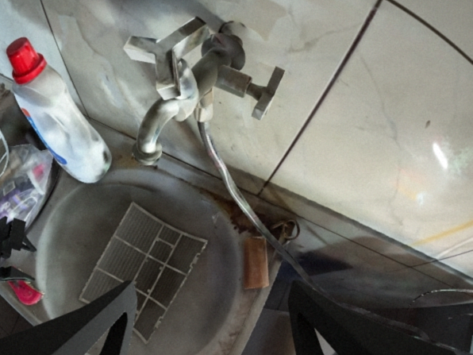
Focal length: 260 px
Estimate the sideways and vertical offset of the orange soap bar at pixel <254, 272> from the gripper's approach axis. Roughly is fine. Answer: 7 cm to the right, 23 cm down
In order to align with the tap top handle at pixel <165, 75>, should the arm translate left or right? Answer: left
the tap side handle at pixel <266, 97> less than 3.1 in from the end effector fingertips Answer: no
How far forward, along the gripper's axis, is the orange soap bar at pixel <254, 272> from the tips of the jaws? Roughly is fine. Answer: approx. 30 cm
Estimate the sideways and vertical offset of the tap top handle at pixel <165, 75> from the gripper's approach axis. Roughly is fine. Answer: 3 cm to the left, 9 cm up
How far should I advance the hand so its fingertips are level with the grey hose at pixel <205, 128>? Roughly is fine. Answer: approx. 23 cm
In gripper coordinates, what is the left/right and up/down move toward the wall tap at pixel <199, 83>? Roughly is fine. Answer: 1 cm to the left, 9 cm up
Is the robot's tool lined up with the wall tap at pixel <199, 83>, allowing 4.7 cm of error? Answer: no
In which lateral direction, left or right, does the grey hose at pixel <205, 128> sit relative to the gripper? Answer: left
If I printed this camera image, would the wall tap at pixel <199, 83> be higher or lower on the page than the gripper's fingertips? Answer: higher
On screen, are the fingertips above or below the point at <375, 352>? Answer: above
